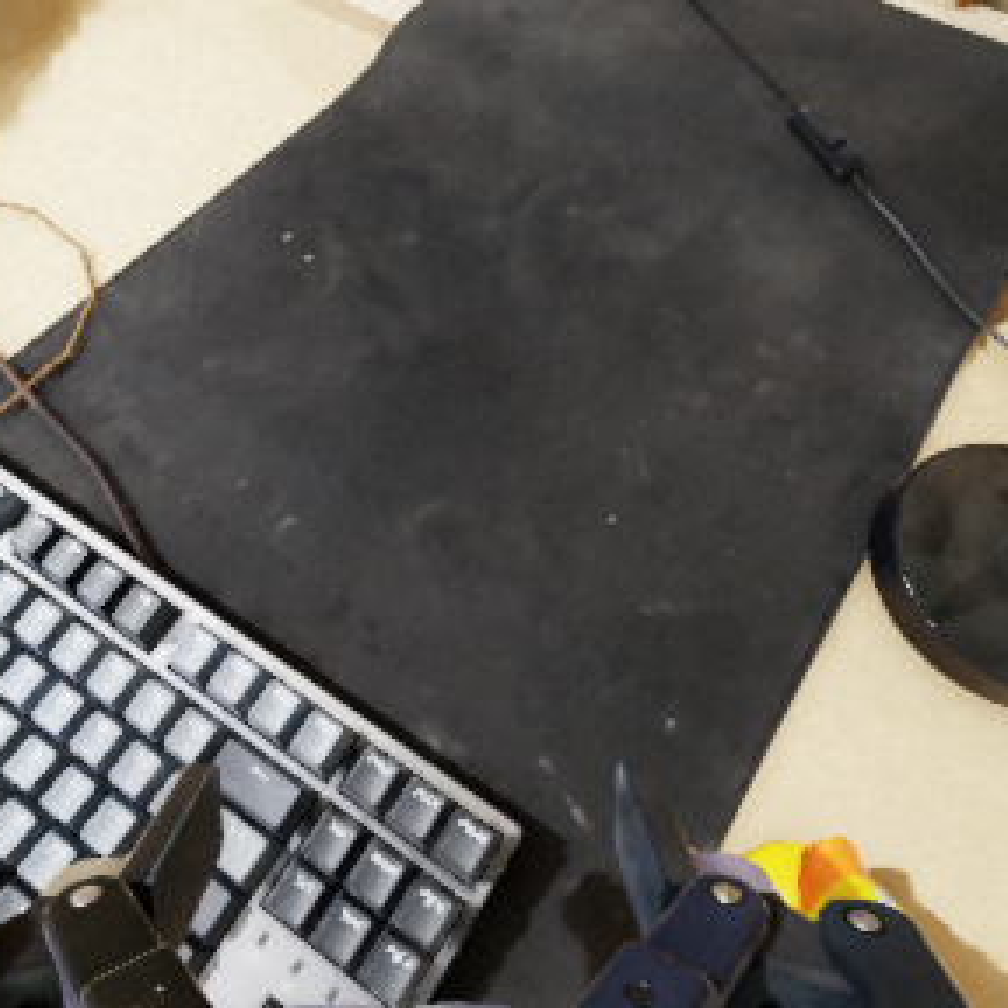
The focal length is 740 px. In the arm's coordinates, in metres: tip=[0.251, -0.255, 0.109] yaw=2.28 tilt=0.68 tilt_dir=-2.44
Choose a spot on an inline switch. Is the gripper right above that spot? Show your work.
Inline switch: at (852, 162)
Spot straight below the gripper: (430, 809)
Error right in the picture: about 0.230 m
Error up in the picture: about 0.337 m
Picture right, in the arm's axes = (cos(yaw), sin(yaw)) = (cos(2.28), sin(2.28)) = (-0.651, 0.759)
Picture up, in the arm's axes = (-sin(yaw), cos(yaw)) = (-0.759, -0.651)
Move = error right * picture right + error up * picture up = 0.230 * (-0.651, 0.759) + 0.337 * (-0.759, -0.651) = (-0.406, -0.045) m
Goal = tip + move = (0.251, -0.255) + (-0.406, -0.045) = (-0.155, -0.300) m
Distance to move = sqrt((-0.406)^2 + (-0.045)^2) = 0.408 m
Lined up (within 0.02 m)? 0.408 >= 0.02, so no
